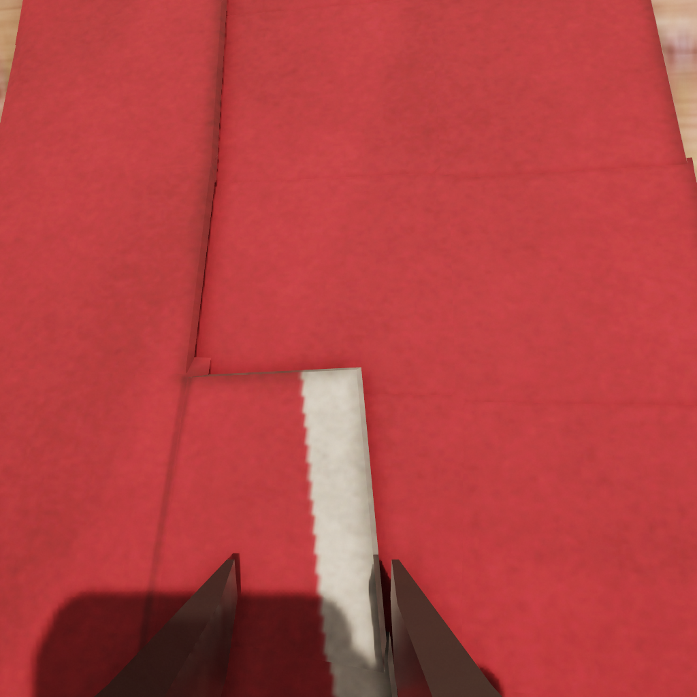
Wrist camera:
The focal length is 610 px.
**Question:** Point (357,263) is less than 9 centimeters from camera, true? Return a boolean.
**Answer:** False

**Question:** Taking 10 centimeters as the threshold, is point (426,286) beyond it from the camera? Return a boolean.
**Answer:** True

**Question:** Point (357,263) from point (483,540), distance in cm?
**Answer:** ~8.4 centimeters

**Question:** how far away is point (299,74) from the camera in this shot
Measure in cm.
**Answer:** ~20.4 centimeters

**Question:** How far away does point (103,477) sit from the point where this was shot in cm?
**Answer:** ~16.3 centimeters

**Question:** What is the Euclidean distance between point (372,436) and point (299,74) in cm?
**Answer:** ~12.5 centimeters

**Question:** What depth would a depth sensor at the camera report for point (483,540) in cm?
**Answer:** ~15.2 centimeters

